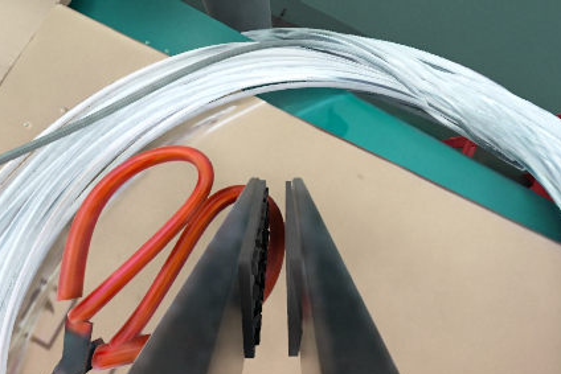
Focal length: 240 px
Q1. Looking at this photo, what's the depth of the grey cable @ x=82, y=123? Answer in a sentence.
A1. It's about 0.11 m away.

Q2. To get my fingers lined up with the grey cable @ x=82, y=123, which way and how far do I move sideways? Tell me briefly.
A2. Best guess: 0.09 m left.

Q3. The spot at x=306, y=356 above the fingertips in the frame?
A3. No.

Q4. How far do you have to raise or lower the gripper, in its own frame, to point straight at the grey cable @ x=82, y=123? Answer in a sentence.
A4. Move 0.03 m up.

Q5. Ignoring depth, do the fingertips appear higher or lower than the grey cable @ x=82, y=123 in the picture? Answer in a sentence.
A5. In the picture, the fingertips appear lower than the grey cable @ x=82, y=123.

